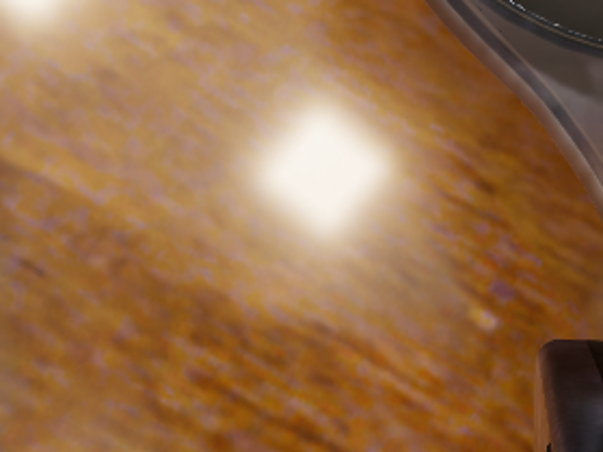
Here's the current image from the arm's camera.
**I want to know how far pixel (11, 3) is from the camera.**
224 mm

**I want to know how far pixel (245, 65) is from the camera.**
224 mm

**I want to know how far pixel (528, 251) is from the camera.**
221 mm

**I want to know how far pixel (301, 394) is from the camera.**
219 mm

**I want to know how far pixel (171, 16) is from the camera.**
224 mm

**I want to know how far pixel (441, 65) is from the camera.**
224 mm

